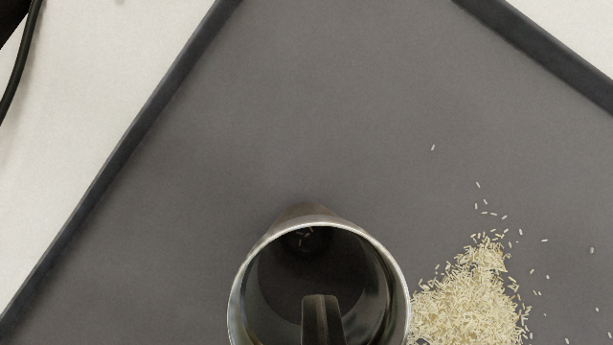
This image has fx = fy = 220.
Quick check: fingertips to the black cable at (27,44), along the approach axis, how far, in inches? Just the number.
5.5
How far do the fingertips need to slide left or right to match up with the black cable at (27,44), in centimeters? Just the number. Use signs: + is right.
-27.8
